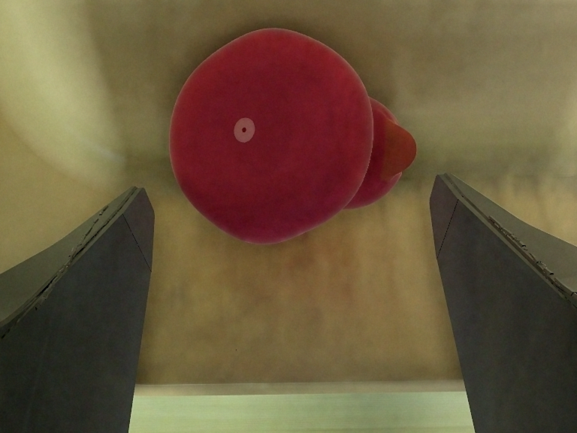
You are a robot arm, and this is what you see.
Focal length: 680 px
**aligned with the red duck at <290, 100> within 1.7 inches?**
Yep

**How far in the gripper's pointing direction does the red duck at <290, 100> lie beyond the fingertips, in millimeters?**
5 millimeters

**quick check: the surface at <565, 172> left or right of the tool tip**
Right

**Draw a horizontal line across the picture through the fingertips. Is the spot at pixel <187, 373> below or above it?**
Below

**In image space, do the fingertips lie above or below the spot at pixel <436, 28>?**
Below

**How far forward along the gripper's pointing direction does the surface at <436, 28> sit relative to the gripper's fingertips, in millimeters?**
32 millimeters

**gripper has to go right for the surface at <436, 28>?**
Yep

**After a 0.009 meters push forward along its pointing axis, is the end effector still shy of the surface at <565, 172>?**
Yep

